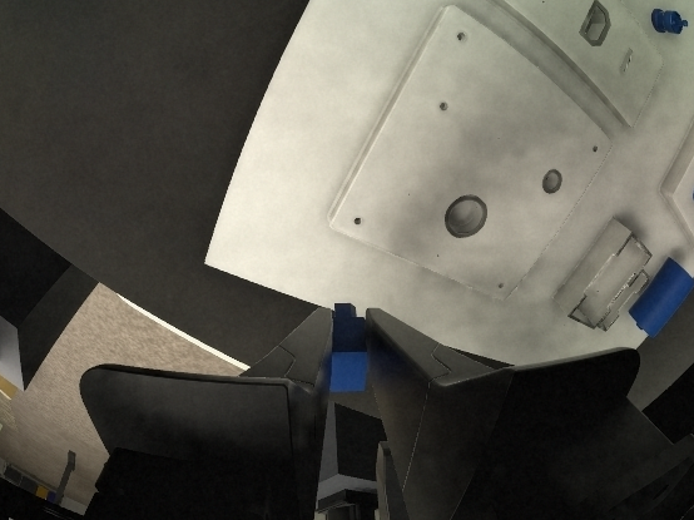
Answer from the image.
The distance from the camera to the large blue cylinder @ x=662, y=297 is 7.1 in.
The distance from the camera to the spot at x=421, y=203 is 5.8 in.
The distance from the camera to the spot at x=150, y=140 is 5.3 in.
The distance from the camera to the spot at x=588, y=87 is 4.9 in.
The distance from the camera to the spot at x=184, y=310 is 7.5 in.
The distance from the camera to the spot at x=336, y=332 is 4.3 in.
